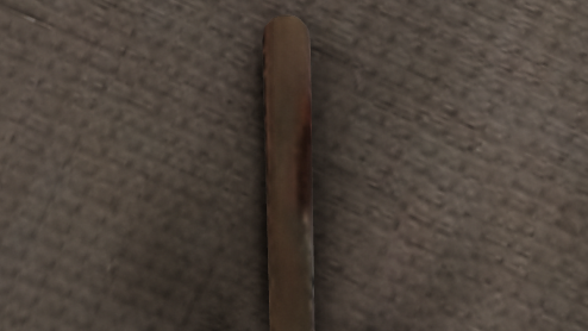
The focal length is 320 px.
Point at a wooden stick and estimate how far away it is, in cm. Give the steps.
Pixel: (295, 287)
Endpoints: (269, 295), (314, 294)
Size in pixels = sqrt((314 - 269)**2 + (295 - 294)**2) = 45 px
Real size ~ 1.5 cm
Distance from the camera = focal length * real size / size in pixels = 320 * 1.5 / 45 = 10.7 cm
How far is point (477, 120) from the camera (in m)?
0.122
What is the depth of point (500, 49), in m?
0.122
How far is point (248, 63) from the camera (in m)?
0.122
